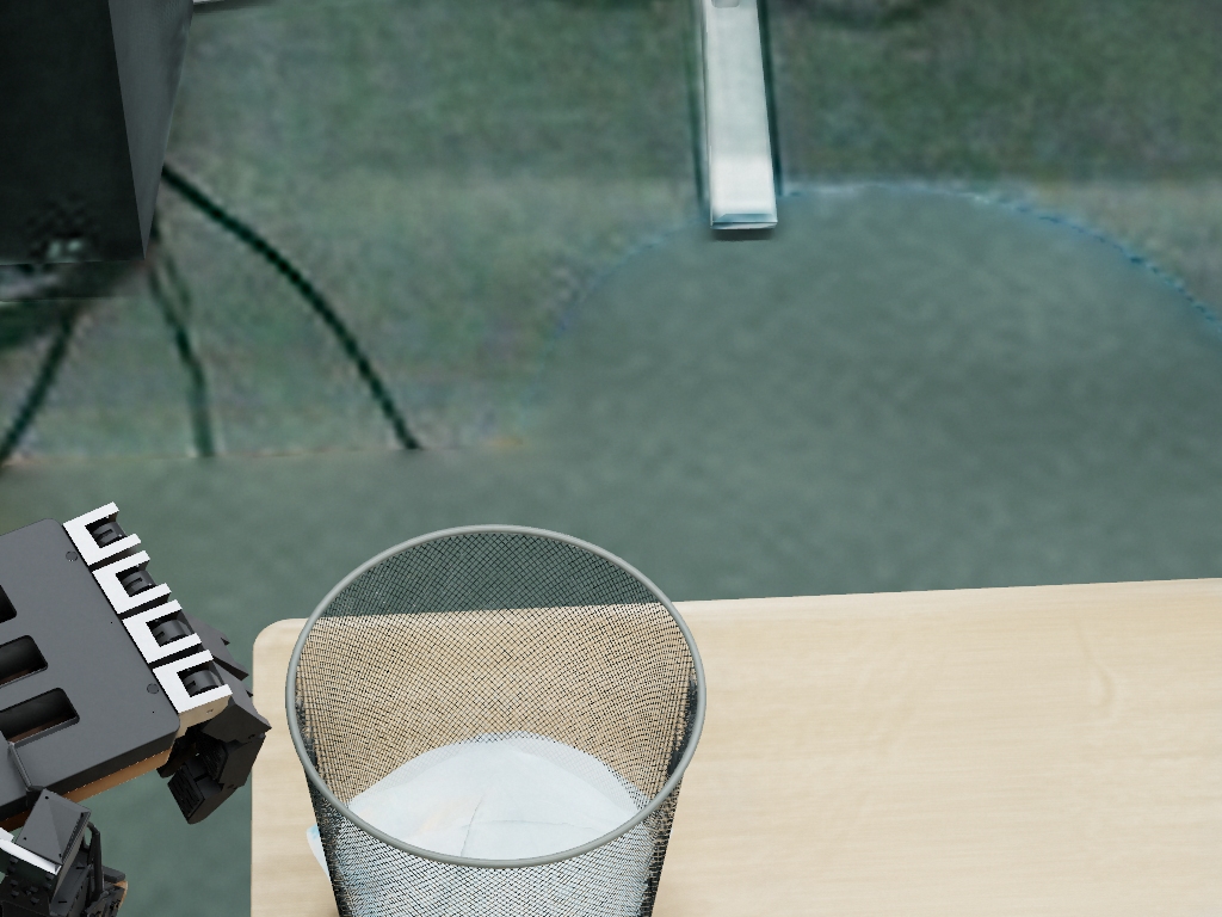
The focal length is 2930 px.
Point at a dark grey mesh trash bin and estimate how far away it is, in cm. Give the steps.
Position in the image: (304, 754)
Edge pixels: (287, 720), (703, 720)
Apparent span = 703 - 287 = 416 px
Real span: about 23.4 cm
Distance from the camera = focal length * real span / apparent span = 2930 * 23.4 / 416 = 164.8 cm
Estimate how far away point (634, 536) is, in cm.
280.6
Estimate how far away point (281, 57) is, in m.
3.22
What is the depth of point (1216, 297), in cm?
302.6
